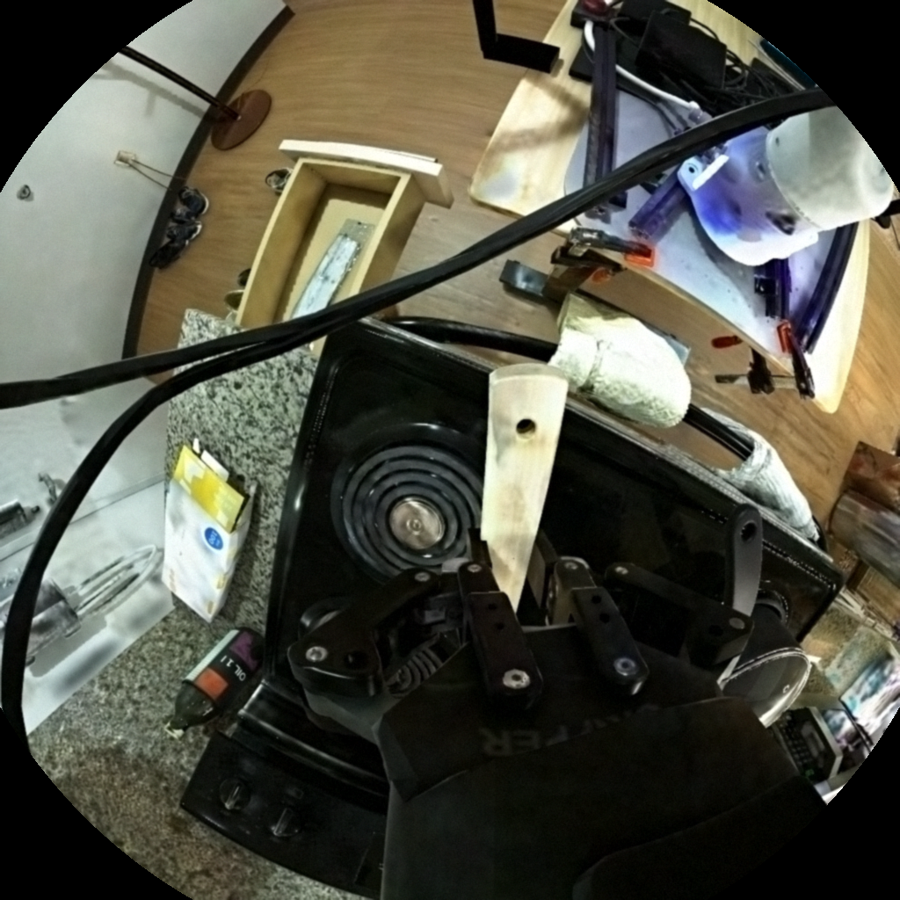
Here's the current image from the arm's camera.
Can you tell me how I should move the hand, sideways, vertically and forward or back, to get to the pale yellow towel near (617, 386) (metres)? Positive means right and up and forward. (0.145, 0.079, 0.180)
Must the end effector translate rightward to align with the black pot near (777, 636)? Reply YES or NO. YES
Along the tool's pointing axis, how far past the tip is the stove burner near (417, 530) (metres)? 0.156
What is the remaining forward travel for the fingers to reach the black pot near (777, 636) (metres)? 0.024
Compute the lateral displacement of the white towel near (766, 479) from the center of the fingertips. Use metres. Positive means right. 0.366
